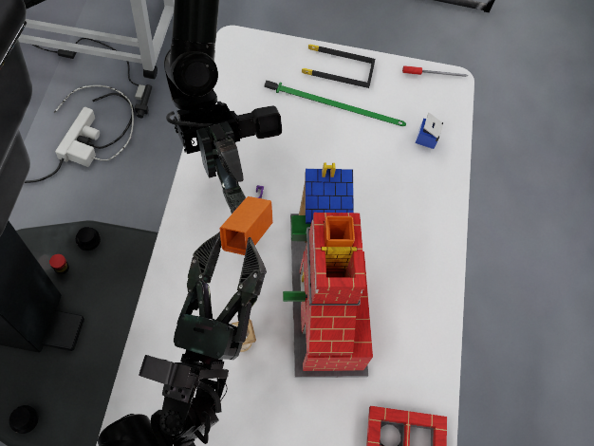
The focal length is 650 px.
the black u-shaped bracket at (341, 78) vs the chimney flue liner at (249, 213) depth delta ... 50 centimeters
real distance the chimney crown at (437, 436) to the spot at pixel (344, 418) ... 16 centimeters
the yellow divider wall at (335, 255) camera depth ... 99 centimeters
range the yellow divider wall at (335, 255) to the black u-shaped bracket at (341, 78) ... 58 centimeters
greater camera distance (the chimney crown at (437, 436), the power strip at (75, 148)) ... the power strip
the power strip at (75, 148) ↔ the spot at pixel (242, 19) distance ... 85 centimeters
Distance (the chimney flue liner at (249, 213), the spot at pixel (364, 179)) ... 46 centimeters
